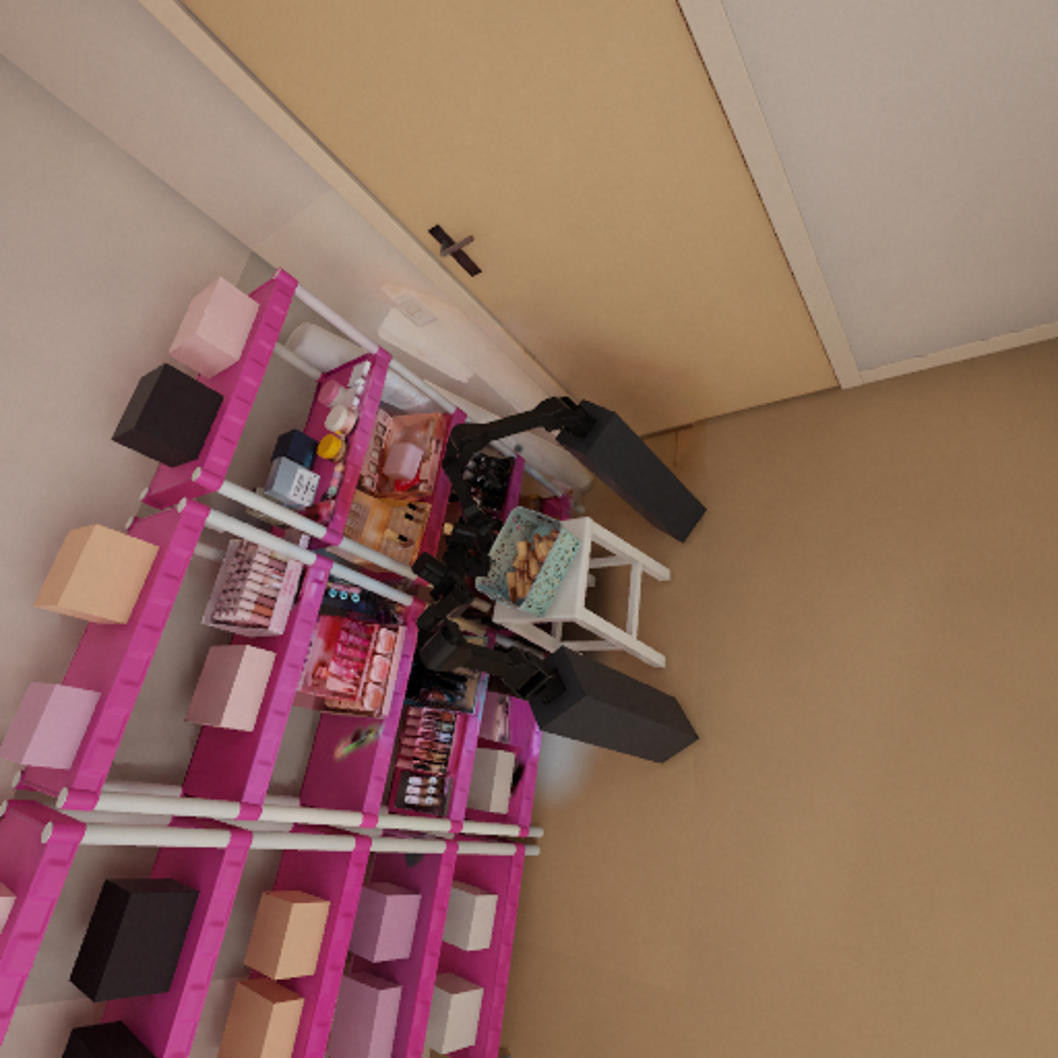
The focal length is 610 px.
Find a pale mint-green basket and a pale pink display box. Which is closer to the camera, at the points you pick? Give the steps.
Pale mint-green basket: at (505, 558), depth ~ 176.8 cm
Pale pink display box: at (277, 614), depth ~ 139.4 cm
Compare the depths: 139.4 < 176.8
Closer to the camera: pale pink display box
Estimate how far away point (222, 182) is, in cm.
157.9
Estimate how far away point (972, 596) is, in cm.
151.9
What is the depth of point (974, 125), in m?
1.199
